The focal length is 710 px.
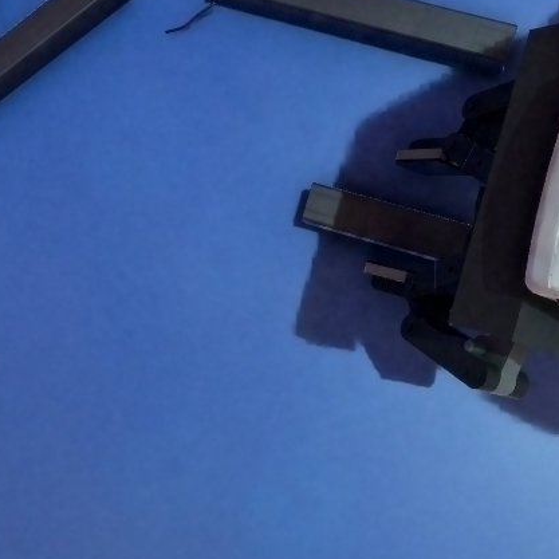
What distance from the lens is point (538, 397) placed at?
37.0cm

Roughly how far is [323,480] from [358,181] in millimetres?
164

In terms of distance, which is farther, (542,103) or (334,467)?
(334,467)

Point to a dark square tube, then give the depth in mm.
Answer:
[380,215], 368 mm

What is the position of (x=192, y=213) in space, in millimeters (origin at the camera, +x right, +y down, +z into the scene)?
(-50, -38, 409)

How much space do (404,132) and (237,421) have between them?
185mm

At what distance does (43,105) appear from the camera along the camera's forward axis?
429mm

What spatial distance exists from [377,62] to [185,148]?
0.394 feet

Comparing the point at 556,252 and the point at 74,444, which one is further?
the point at 74,444

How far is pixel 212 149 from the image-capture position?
0.41m

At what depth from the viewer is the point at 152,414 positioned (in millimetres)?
408

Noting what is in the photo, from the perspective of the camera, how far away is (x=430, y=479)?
0.38 metres

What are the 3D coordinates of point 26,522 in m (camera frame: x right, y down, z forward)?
(-0.146, 0.140, 0.419)

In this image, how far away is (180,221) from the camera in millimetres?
410

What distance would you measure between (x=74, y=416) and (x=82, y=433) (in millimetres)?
11

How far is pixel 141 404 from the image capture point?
1.343 ft

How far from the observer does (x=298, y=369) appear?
1.291 ft

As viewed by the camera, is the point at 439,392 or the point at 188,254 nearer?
the point at 439,392
